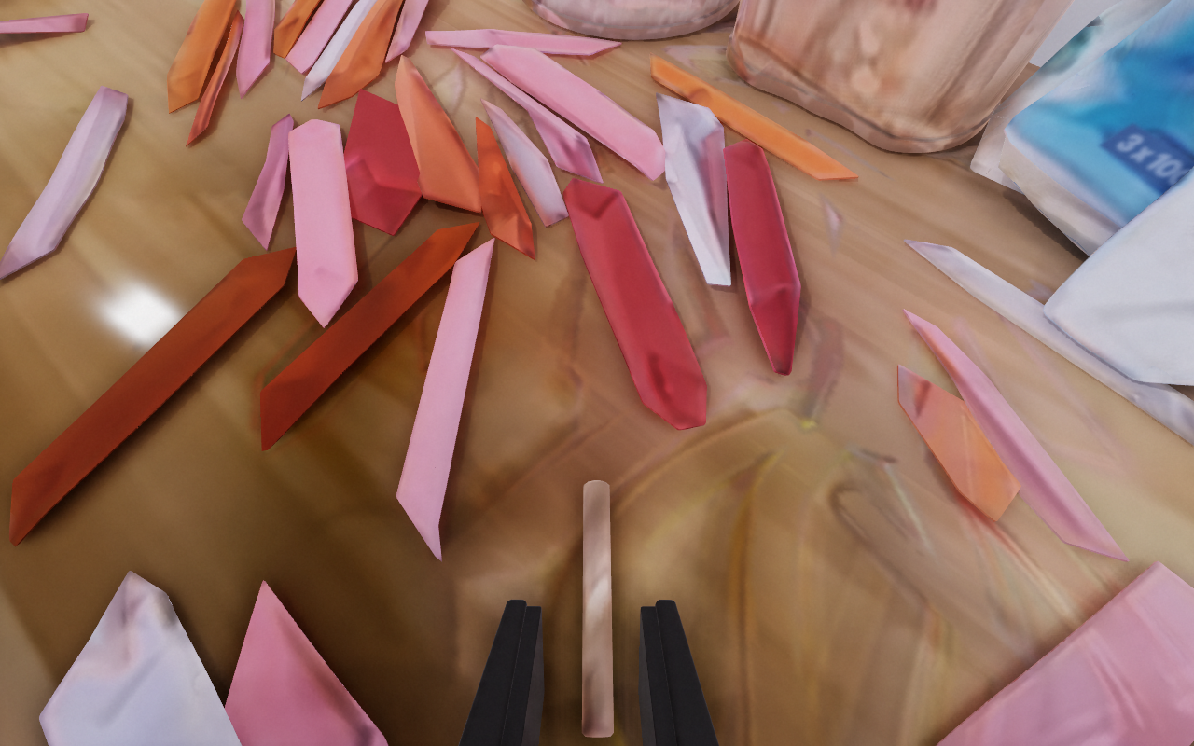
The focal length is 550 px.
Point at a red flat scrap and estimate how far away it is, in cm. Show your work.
Position in the image: (381, 146)
Edge pixels: (345, 166), (414, 157)
Size in pixels = √((414 - 345)² + (166 - 157)²) = 70 px
Actual size ≈ 2.5 cm
Depth = focal length · actual size / size in pixels = 550 · 2.5 / 70 = 19.6 cm
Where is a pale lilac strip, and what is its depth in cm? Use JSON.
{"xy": [105, 107], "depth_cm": 21.8}
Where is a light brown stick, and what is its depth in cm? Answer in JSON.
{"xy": [594, 536], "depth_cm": 13.2}
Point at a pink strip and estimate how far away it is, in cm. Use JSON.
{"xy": [469, 298], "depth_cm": 17.2}
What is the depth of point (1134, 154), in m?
0.17
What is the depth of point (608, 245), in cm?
18.2
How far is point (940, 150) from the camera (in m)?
0.21
